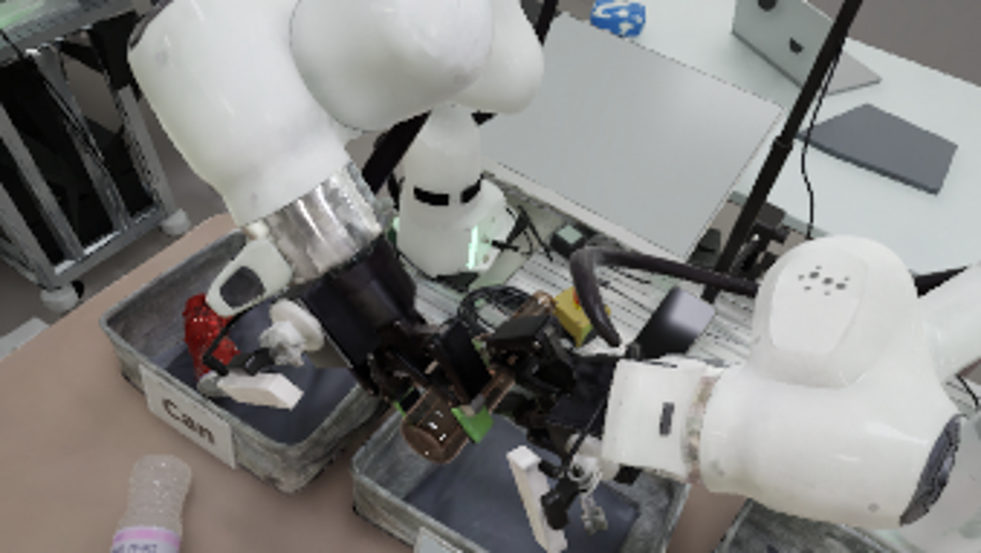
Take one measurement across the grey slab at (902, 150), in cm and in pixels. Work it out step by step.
Real size: about 24.7 cm
Edges: (825, 120), (948, 168)
Size in the image = sqrt((948 - 825)^2 + (168 - 120)^2) = 132 px
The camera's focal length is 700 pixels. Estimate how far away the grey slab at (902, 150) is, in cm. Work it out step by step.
Distance from the camera = focal length * real size / size in the image = 700 * 24.7 / 132 = 131.0 cm
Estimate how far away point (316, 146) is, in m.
0.440
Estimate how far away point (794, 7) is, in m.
1.336
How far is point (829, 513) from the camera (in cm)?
40.5
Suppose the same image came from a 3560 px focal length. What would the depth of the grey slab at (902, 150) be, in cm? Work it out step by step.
Distance from the camera = focal length * real size / size in the image = 3560 * 24.7 / 132 = 666.2 cm
